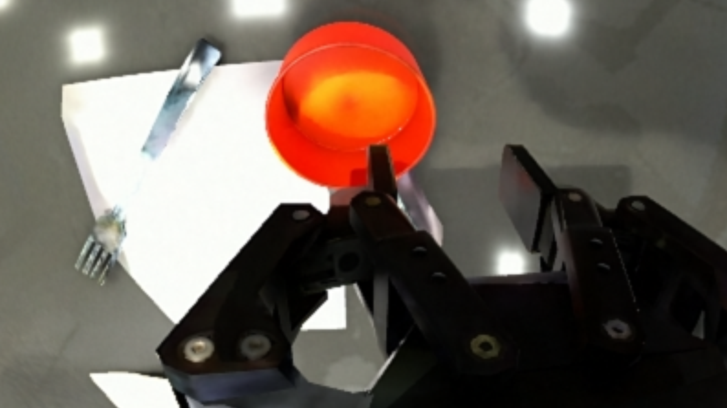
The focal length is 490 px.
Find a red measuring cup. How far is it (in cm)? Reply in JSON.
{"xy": [389, 105], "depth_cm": 23.9}
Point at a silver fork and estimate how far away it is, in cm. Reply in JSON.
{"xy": [195, 75], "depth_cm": 23.0}
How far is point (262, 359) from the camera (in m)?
0.078
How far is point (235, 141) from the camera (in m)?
0.255
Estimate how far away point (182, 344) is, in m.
0.079
